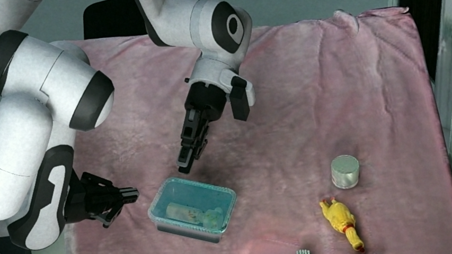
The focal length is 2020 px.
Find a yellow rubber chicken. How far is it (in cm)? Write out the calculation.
Position in the image: (333, 212)
Endpoints: (331, 205), (365, 250)
Size in the image = sqrt((365 - 331)**2 + (250 - 205)**2) = 56 px
Physical size ~ 11.1 cm
Distance from the camera = focal length * physical size / size in the image = 2020 * 11.1 / 56 = 400.4 cm
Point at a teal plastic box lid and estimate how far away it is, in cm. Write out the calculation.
Position in the image: (199, 207)
Endpoints: (154, 197), (231, 213)
Size in the image = sqrt((231 - 154)**2 + (213 - 197)**2) = 79 px
Physical size ~ 15.1 cm
Distance from the camera = focal length * physical size / size in the image = 2020 * 15.1 / 79 = 386.1 cm
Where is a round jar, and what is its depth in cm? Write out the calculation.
Position in the image: (343, 177)
Endpoints: (345, 155), (345, 186)
Size in the image = 186 - 155 = 31 px
Physical size ~ 6.1 cm
Distance from the camera = focal length * physical size / size in the image = 2020 * 6.1 / 31 = 397.5 cm
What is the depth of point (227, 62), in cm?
389.7
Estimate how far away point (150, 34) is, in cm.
389.4
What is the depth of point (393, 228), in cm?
378.6
